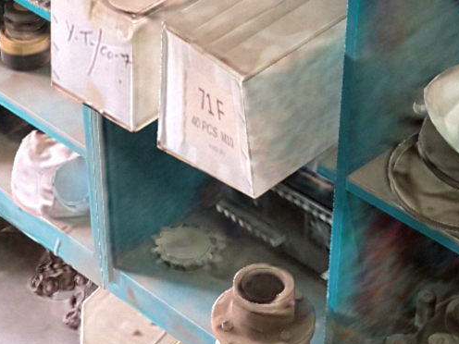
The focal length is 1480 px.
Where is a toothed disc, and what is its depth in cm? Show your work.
Location: (189, 256)
Endpoints: (155, 251), (212, 244)
Size in the image = sqrt((212 - 155)**2 + (251 - 244)**2) = 57 px
Physical size ~ 9.1 cm
Distance from the camera = focal length * physical size / size in the image = 1480 * 9.1 / 57 = 236.3 cm
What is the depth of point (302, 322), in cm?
190.0
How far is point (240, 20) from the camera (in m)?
1.73
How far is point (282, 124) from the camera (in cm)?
171.9
